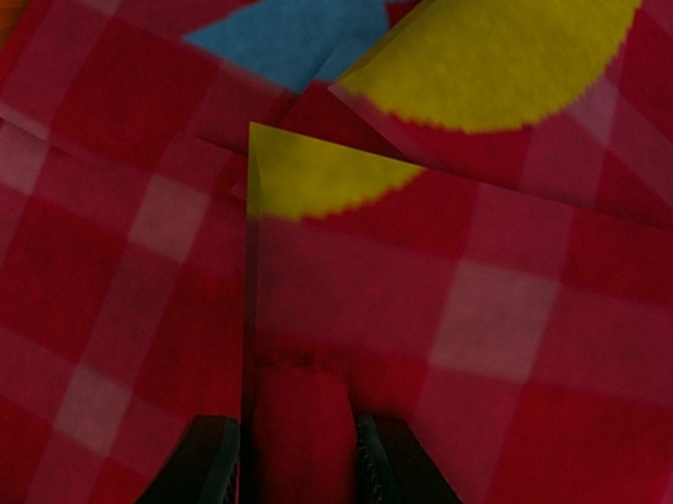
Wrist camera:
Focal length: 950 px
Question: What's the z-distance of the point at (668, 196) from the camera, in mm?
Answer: 151 millimeters

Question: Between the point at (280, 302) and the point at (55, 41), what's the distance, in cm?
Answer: 10.9 centimeters

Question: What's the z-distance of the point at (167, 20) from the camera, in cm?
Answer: 19.1 centimeters

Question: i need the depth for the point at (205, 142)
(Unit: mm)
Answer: 183 millimeters

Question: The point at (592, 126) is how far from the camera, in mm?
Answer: 145 millimeters

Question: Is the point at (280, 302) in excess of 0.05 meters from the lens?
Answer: yes

